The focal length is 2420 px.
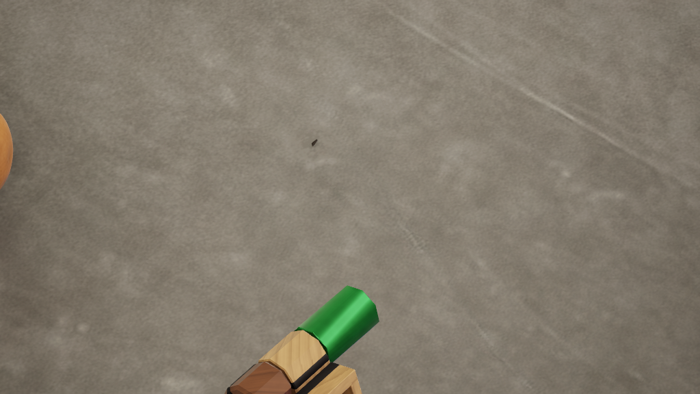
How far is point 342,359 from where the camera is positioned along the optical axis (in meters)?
0.973

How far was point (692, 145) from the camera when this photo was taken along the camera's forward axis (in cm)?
106.7

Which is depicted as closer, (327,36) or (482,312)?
(482,312)

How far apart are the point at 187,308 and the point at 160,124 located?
11.0 centimetres

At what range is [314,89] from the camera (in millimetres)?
1086

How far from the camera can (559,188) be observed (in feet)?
3.431

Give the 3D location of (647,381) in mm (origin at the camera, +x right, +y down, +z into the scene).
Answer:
(119, 74, 970)

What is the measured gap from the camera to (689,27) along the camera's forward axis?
3.686 ft

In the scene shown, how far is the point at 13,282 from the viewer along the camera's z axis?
3.271 ft

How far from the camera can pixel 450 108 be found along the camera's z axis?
3.541 ft

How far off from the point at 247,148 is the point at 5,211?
109mm

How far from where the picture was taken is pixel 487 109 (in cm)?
108.0

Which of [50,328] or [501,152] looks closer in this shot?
[50,328]

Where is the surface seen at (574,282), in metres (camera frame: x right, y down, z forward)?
(0.093, 0.036, 1.007)

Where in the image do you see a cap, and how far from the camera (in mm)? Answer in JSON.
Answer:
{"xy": [350, 311], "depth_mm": 741}

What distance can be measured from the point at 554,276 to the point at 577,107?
10.4 centimetres

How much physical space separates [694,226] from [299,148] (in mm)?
175
